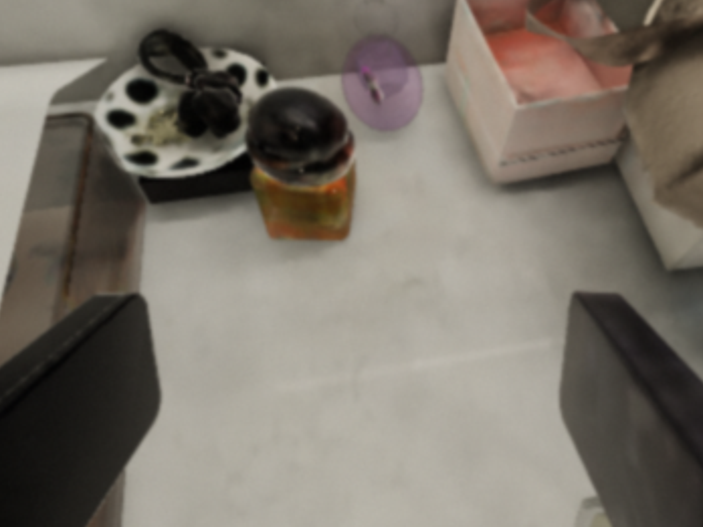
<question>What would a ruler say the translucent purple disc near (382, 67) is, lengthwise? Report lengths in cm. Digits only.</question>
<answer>7.1</answer>
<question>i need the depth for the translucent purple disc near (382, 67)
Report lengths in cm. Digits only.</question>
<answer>29.7</answer>
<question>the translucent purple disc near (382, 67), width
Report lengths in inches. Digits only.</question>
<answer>1.7</answer>
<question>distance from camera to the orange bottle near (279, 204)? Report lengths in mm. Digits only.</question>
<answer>253</answer>
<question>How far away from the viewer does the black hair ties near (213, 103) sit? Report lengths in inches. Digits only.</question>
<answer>10.3</answer>
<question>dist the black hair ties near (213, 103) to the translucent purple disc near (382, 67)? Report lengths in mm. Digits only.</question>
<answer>97</answer>
